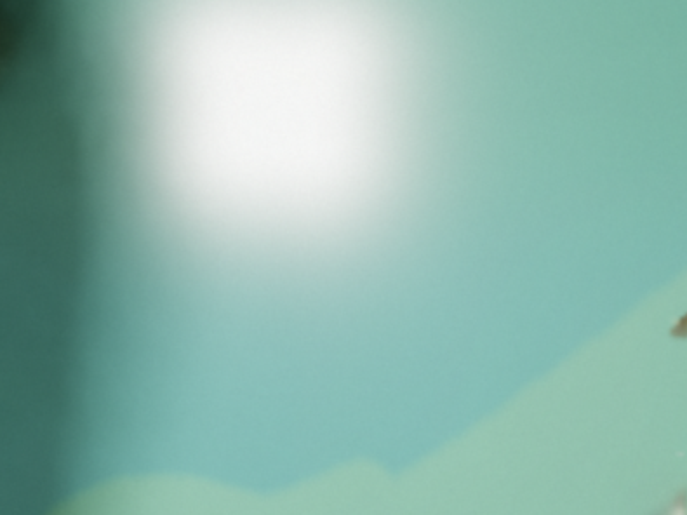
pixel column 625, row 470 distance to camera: 17.8 centimeters
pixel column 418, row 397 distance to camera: 17.8 centimeters
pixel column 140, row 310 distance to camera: 17.7 centimeters
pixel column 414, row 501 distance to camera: 18.1 centimeters
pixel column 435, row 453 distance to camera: 17.9 centimeters
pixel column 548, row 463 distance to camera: 17.9 centimeters
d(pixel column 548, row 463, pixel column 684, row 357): 2.4 centimeters
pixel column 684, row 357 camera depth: 17.4 centimeters
